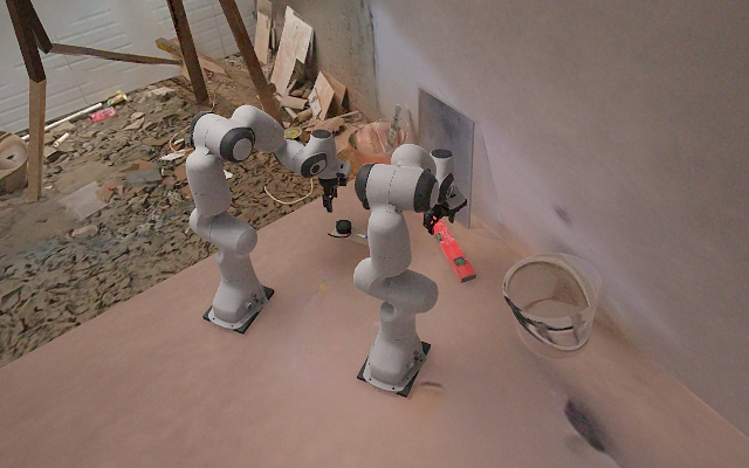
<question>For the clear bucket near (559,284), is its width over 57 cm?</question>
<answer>No</answer>
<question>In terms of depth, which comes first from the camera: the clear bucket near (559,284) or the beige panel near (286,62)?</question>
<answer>clear bucket</answer>
